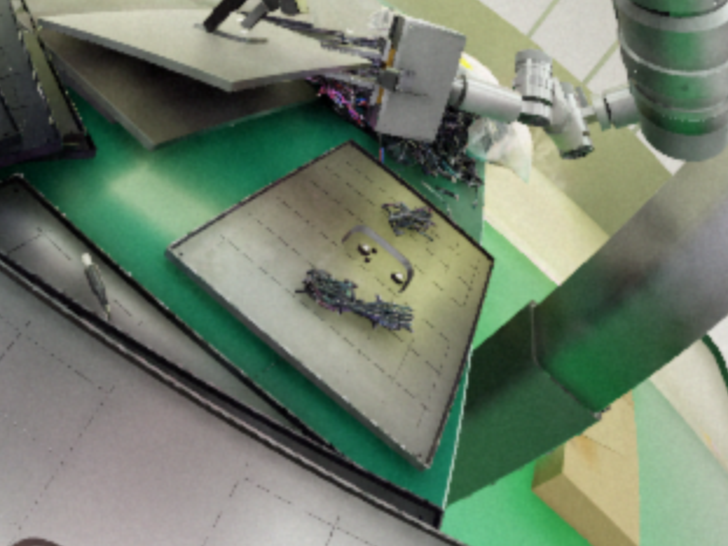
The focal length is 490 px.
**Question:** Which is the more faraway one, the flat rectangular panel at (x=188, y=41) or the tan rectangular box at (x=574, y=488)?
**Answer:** the tan rectangular box

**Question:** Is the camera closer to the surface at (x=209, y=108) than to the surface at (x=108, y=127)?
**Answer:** no

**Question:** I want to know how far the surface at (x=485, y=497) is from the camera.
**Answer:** 145.2 centimeters

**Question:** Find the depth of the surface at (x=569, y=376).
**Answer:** 61.5 centimeters

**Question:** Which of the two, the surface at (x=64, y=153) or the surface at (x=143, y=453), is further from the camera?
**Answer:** the surface at (x=64, y=153)

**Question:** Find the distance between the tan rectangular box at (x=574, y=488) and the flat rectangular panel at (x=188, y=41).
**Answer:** 174.2 centimeters

